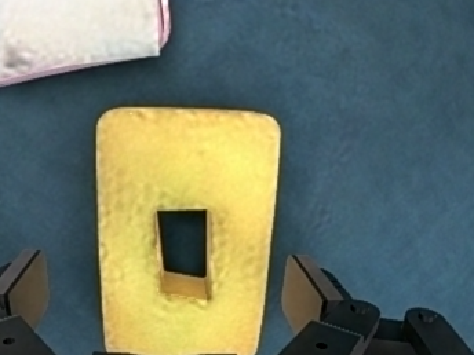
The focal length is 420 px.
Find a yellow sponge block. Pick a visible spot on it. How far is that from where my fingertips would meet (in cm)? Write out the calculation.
Where the fingertips would meet: at (165, 271), depth ≈ 15.2 cm
Yellow sponge block: at (131, 190), depth ≈ 16.1 cm
Forward = object depth - fingertip depth = 16.1 - 15.2 = 0.9 cm
Right of the fingertips ≈ -1.4 cm
Down from the fingertips ≈ -3.0 cm
Distance = sqrt(forward^2 + right^2 + down^2) = sqrt(0.9^2 + (-1.4)^2 + (-3.0)^2) = 3.4 cm
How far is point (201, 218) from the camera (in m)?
0.191
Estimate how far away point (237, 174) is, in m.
0.159
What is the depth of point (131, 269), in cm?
17.1
